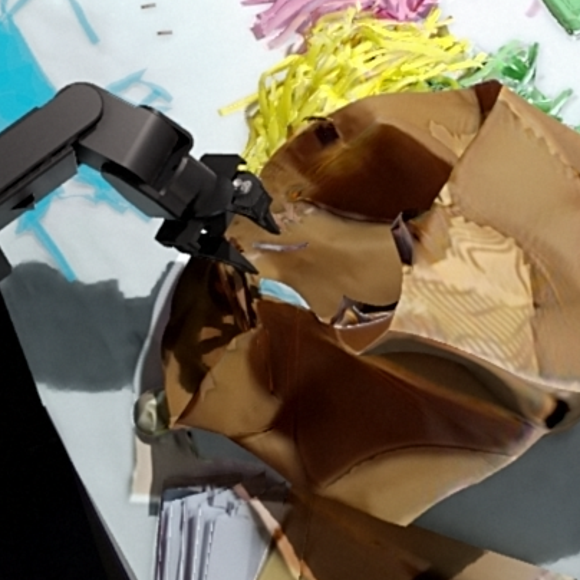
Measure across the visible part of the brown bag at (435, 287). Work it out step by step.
Physical span ≈ 41.7 cm
Opposite edges: (326, 498), (531, 103)
Span in pixels = √((531 - 326)² + (498 - 103)²) = 445 px
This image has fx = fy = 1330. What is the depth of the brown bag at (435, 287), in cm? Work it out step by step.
Distance from the camera = focal length · physical span / span in pixels = 1330 · 41.7 / 445 = 124.6 cm
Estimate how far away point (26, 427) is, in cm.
182.7
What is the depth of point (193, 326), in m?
1.347
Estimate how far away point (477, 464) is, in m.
1.199
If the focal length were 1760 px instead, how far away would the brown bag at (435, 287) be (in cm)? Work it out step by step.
Distance from the camera = focal length · physical span / span in pixels = 1760 · 41.7 / 445 = 164.9 cm
